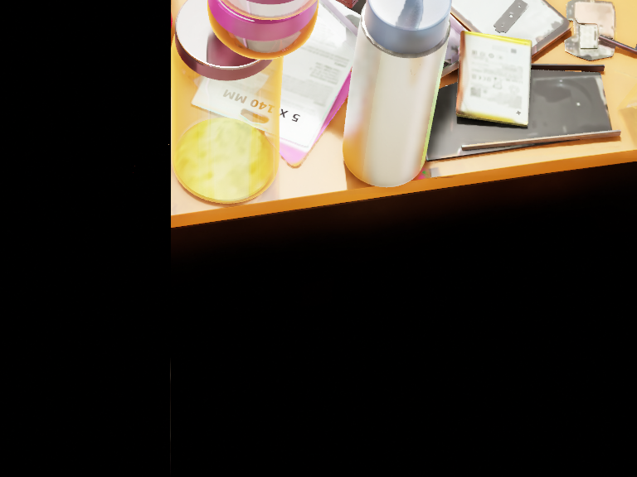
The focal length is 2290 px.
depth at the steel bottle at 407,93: 1.98 m
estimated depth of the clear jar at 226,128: 1.99 m
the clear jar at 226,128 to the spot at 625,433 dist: 0.89 m
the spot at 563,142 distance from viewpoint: 2.15 m
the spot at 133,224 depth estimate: 1.77 m
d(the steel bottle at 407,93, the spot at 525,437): 0.77 m
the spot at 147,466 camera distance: 2.13 m
